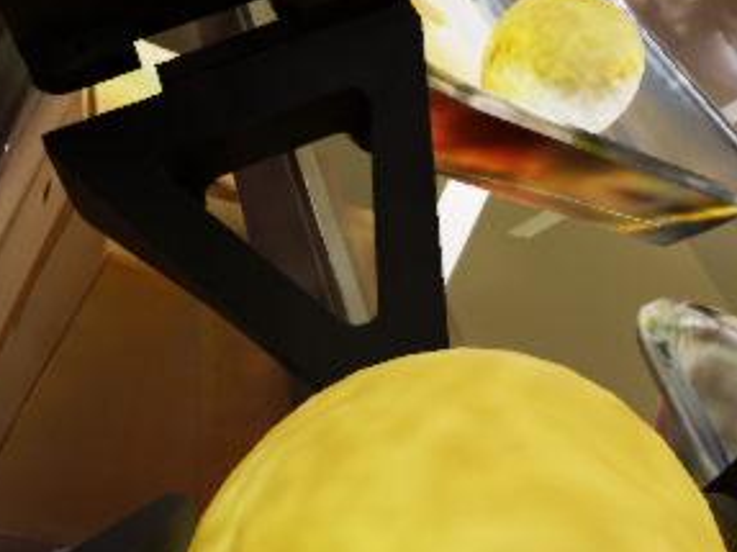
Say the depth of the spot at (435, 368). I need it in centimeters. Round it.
10 cm
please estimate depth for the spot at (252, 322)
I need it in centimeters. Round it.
16 cm
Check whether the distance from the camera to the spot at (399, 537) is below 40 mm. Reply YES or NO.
NO
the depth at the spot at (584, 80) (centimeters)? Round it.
39 cm
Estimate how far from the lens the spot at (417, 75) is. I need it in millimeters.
191 mm
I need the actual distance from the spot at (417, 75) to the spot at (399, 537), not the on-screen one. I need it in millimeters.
122 mm
